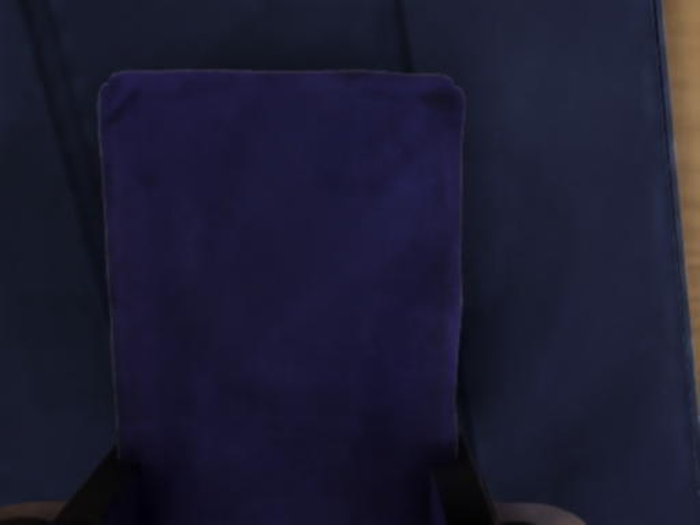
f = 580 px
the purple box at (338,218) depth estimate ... 7.7cm
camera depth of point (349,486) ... 8.3cm
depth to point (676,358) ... 13.3cm
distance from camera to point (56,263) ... 13.0cm
